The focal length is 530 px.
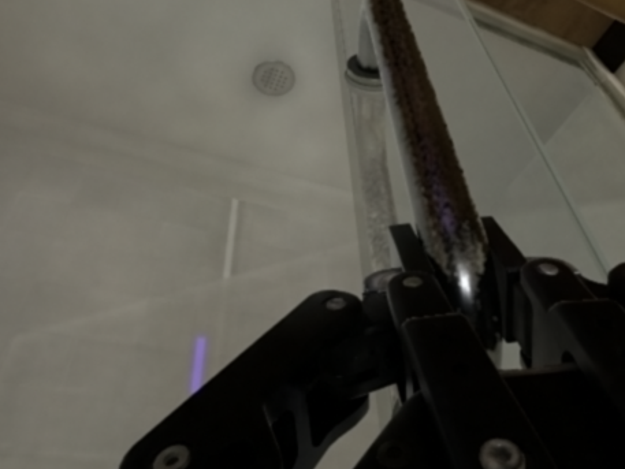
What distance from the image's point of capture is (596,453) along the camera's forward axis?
78 mm

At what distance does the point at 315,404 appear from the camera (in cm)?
12.6

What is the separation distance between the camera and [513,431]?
0.244 ft

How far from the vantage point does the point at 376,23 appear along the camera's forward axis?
0.722 feet

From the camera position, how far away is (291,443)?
0.108 meters

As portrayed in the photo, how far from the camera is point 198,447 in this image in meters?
0.085

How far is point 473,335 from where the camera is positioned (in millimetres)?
95

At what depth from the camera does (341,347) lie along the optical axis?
0.387ft

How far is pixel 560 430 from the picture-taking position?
8.3 centimetres
